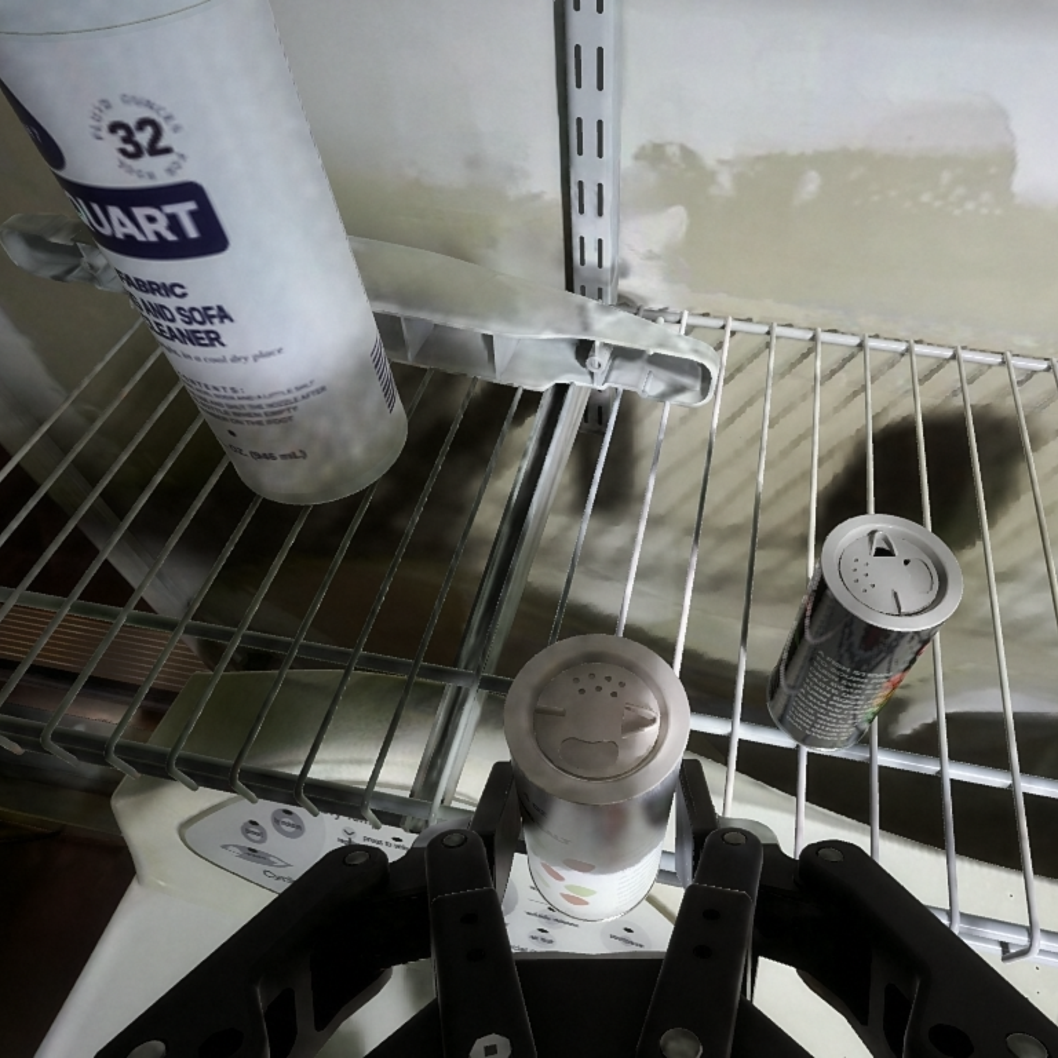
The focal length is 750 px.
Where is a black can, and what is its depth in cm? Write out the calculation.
Pixel: (852, 670)
Opposite edges: (804, 594), (909, 670)
Size in the image = √((909 - 804)² + (670 - 594)²) = 130 px
Real size ≈ 3.8 cm
Depth = focal length × real size / size in the image = 750 × 3.8 / 130 = 21.9 cm
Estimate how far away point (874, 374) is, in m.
0.477
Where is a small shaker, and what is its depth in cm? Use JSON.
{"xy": [615, 737], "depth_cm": 16.2}
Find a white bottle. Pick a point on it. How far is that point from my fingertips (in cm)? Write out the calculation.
Where the fingertips would meet: pixel (596, 790), depth ≈ 20.1 cm
White bottle: pixel (218, 196), depth ≈ 22.9 cm
Ahead = object depth - fingertip depth = 22.9 - 20.1 = 2.8 cm
Right of the fingertips ≈ -11.6 cm
Down from the fingertips ≈ -17.2 cm
Distance = √(ahead² + right² + down²) = √(2.8² + (-11.6)² + (-17.2)²) = 20.9 cm
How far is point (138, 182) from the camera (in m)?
0.219
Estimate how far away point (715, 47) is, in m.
0.347
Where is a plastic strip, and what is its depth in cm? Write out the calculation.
Pixel: (584, 345)
Opposite edges: (515, 386), (537, 282)
Size in the image = √((537 - 515)² + (386 - 282)²) = 106 px
Real size ≈ 5.5 cm
Depth = focal length × real size / size in the image = 750 × 5.5 / 106 = 38.9 cm
